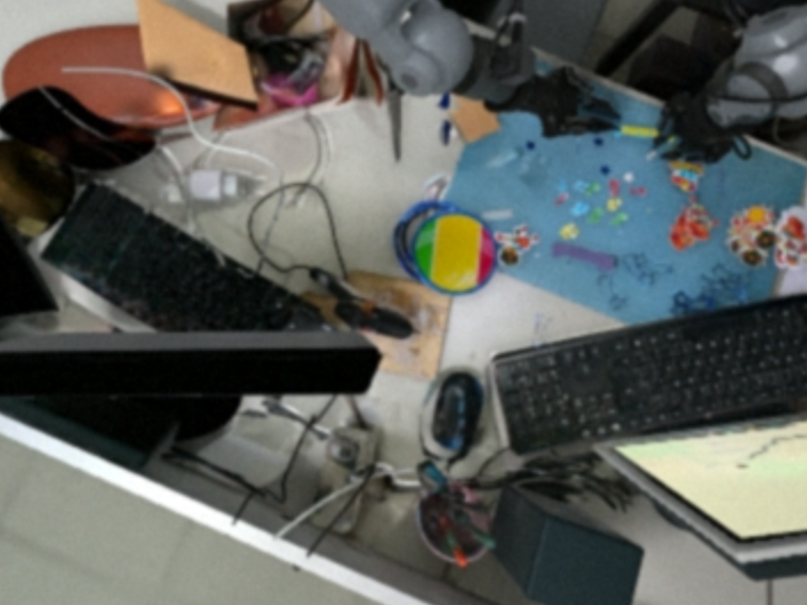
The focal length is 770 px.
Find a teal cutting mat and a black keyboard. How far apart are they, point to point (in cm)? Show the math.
Teal cutting mat: at (528, 186), depth ~ 104.3 cm
Black keyboard: at (741, 354), depth ~ 98.8 cm
Difference in the image plane ~ 33.8 cm
Depth difference = 104.3 - 98.8 = 5.5 cm
Distance = sqrt(difference in the image plane**2 + depth difference**2) = sqrt(33.8**2 + 5.5**2) = 34.2 cm
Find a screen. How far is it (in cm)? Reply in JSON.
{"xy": [707, 482], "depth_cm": 74.7}
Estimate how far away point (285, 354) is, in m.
0.628
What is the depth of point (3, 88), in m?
1.037
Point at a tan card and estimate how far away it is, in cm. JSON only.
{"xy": [212, 74], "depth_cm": 96.7}
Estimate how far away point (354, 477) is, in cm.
90.2
